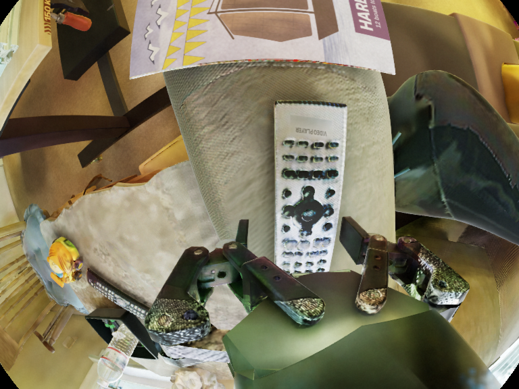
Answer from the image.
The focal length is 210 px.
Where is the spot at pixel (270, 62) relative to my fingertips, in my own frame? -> Left by 1.9 cm, then up by 12.7 cm, then forward by 1.7 cm.
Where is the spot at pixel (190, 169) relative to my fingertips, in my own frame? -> Left by 13.0 cm, then up by 1.7 cm, then forward by 15.8 cm.
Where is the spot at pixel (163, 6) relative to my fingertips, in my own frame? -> Left by 11.0 cm, then up by 19.1 cm, then forward by 1.3 cm.
